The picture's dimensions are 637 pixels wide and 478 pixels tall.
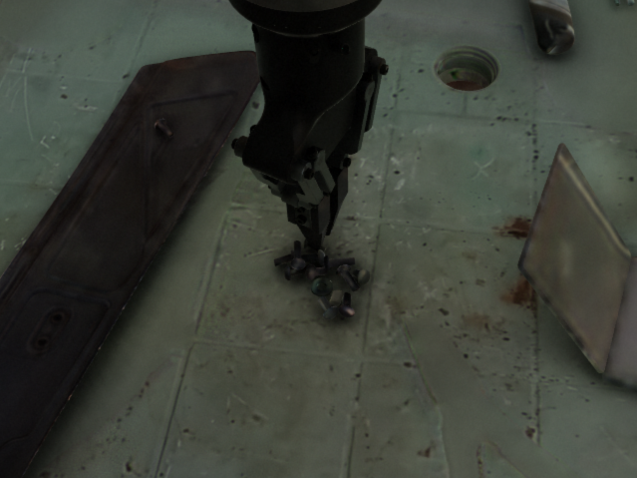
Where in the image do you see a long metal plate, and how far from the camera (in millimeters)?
(146, 200), 525 millimeters

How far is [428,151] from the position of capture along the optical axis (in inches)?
21.51

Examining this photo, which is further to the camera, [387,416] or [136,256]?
[136,256]

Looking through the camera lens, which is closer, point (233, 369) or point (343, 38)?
point (343, 38)

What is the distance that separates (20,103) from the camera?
58.4 centimetres

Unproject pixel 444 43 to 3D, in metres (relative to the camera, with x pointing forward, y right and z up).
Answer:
(0.606, 0.092, 0.143)

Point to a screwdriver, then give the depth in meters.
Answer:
[553,0], 0.596 meters

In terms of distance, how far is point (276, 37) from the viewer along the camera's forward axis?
344mm

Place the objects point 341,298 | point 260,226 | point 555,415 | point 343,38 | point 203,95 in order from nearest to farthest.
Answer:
point 343,38
point 555,415
point 341,298
point 260,226
point 203,95

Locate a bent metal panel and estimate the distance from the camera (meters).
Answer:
(620, 295), 0.466 meters

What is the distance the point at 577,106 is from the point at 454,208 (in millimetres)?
126

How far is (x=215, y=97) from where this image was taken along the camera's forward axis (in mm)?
578

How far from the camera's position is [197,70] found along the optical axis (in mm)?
591

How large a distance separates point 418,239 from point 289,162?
0.500ft

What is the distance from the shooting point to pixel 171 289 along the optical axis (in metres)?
0.490

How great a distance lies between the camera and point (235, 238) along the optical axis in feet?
1.674

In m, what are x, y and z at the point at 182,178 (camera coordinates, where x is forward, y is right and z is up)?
(0.535, -0.087, 0.039)

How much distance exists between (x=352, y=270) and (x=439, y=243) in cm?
5.6

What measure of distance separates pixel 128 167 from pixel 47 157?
5.7cm

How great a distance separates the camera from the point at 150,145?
55.4 centimetres
